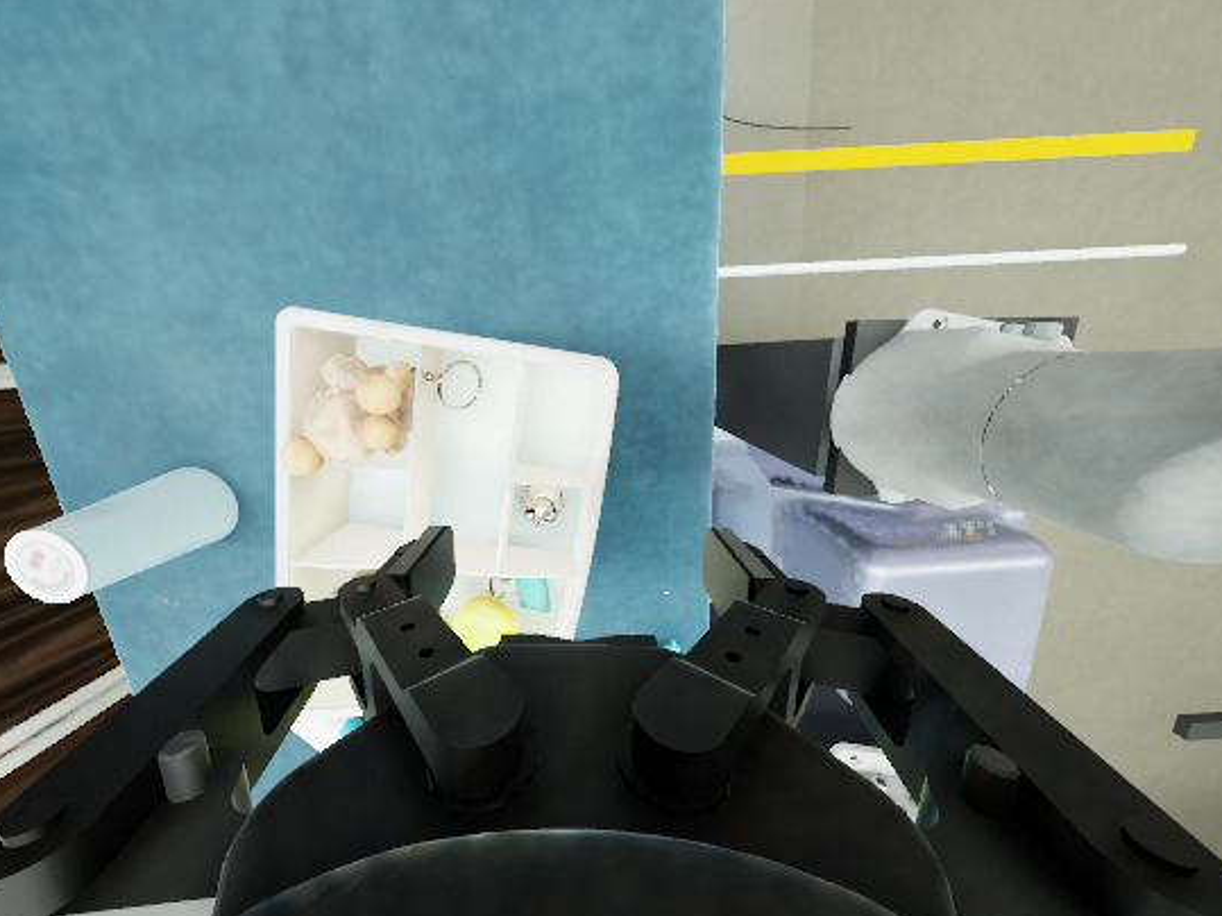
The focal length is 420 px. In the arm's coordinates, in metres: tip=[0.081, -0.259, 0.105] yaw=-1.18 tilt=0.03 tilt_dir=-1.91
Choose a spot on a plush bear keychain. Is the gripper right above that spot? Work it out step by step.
Plush bear keychain: pixel (379, 395)
Spot straight below the gripper: (574, 469)
Offset right in the picture ≈ -0.083 m
Offset up in the picture ≈ 0.050 m
Picture right, in the arm's axes = (cos(yaw), sin(yaw)) = (cos(-1.18), sin(-1.18)) = (0.381, -0.925)
Picture up, in the arm's axes = (-sin(yaw), cos(yaw)) = (0.925, 0.381)
Move = offset right * picture right + offset up * picture up = -0.083 * (0.381, -0.925) + 0.050 * (0.925, 0.381) = (0.015, 0.096) m
Goal = tip + move = (0.081, -0.259) + (0.015, 0.096) = (0.096, -0.163) m
Length of the move = sqrt(0.015^2 + 0.096^2) = 0.097 m
Lined up (within 0.02 m)? 0.097 >= 0.02, so no
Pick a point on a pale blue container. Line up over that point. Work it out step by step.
Pale blue container: pixel (180, 511)
Spot straight below the gripper: (574, 469)
Offset right in the picture ≈ -0.364 m
Offset up in the picture ≈ -0.074 m
Picture right, in the arm's axes = (cos(yaw), sin(yaw)) = (cos(-1.18), sin(-1.18)) = (0.381, -0.925)
Picture up, in the arm's axes = (-sin(yaw), cos(yaw)) = (0.925, 0.381)
Move = offset right * picture right + offset up * picture up = -0.364 * (0.381, -0.925) + (-0.074) * (0.925, 0.381) = (-0.207, 0.309) m
Goal = tip + move = (0.081, -0.259) + (-0.207, 0.309) = (-0.126, 0.050) m
Length of the move = sqrt((-0.207)^2 + 0.309^2) = 0.372 m
Lined up before the move (within 0.02 m)? 0.372 >= 0.02, so no
